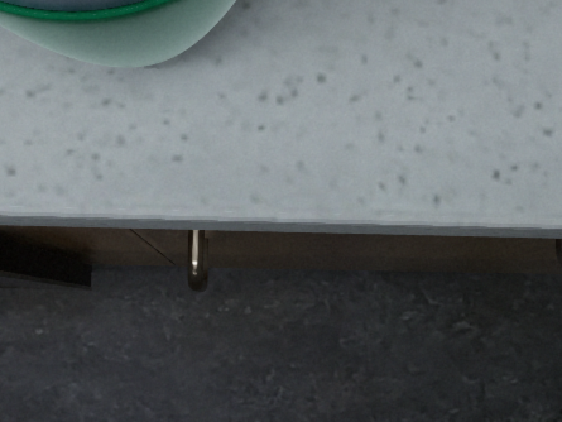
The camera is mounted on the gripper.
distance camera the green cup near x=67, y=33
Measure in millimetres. It's about 146 millimetres away.
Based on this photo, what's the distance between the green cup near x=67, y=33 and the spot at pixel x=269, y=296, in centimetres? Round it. Straight line: 95 centimetres.
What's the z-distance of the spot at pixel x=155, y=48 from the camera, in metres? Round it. 0.17 metres.
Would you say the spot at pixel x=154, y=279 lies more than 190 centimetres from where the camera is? No.
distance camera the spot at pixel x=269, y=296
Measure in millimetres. Maybe 1089 millimetres.
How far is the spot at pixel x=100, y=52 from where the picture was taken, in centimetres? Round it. The camera is 17 centimetres from the spot at pixel x=100, y=52.
